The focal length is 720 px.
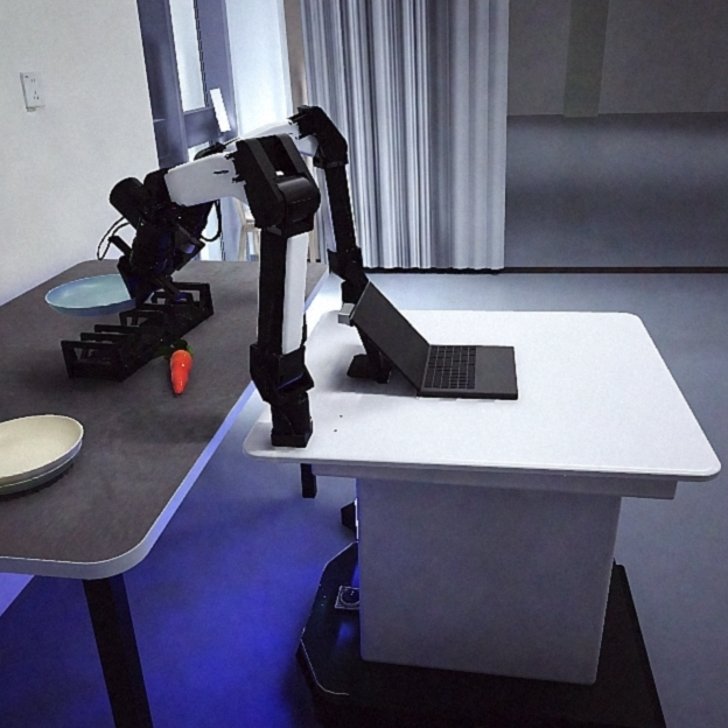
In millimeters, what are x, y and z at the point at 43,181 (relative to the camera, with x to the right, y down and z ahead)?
(-884, -504, 1997)

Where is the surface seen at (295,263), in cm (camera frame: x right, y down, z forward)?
(-9.6, -14.1, 101.5)

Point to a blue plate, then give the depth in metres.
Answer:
[65, 300], 1.358 metres

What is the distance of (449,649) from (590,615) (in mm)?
288

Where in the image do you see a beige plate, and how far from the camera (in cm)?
(41, 438), 115.1 cm

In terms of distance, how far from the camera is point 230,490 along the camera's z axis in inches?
93.73

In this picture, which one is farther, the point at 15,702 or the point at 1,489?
the point at 15,702

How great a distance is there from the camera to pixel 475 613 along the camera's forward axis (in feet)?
4.633

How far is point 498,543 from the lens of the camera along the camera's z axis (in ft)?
4.392

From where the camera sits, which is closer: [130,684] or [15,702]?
[130,684]

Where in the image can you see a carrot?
(179, 368)

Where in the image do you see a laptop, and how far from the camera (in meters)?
(426, 358), 1.399 meters

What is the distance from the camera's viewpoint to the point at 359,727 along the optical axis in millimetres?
1454

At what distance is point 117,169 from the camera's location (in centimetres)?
240.8

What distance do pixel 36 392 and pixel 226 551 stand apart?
0.917m

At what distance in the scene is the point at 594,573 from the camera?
52.48 inches

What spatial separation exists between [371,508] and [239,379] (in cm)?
34.6

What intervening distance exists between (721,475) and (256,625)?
158.3 centimetres

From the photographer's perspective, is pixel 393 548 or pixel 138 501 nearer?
pixel 138 501

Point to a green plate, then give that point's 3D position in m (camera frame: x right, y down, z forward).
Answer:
[15, 489], at (-0.487, 0.175, 1.011)

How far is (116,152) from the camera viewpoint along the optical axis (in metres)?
2.396

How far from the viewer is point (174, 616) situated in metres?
1.852

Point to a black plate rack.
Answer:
(104, 357)
